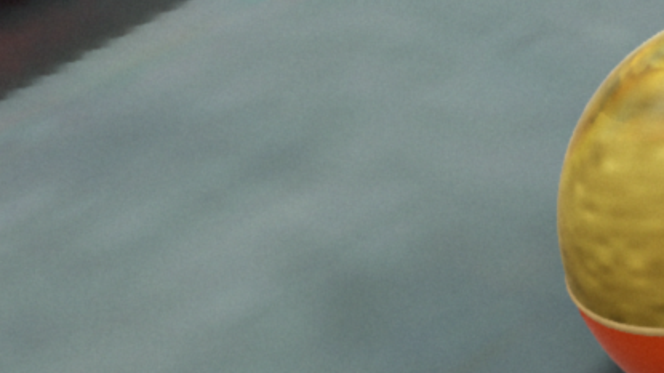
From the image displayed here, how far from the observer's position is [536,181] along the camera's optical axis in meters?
0.35

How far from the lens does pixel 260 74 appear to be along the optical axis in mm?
388

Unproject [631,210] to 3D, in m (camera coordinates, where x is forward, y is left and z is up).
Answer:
(0.278, -0.033, -0.003)

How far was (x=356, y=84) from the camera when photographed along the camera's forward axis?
383mm

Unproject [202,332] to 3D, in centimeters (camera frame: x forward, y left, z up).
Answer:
(33.1, 1.7, -1.9)

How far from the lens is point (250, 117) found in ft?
1.24

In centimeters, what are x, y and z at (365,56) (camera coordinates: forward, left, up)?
(39.0, -0.5, 2.0)

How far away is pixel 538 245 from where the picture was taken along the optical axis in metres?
0.34

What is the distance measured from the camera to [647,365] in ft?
0.94

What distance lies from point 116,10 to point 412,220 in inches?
3.30

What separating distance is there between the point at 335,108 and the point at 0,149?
5.0 cm

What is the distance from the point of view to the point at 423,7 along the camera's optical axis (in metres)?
0.40

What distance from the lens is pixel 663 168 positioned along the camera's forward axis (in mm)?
276

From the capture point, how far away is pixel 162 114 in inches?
14.99
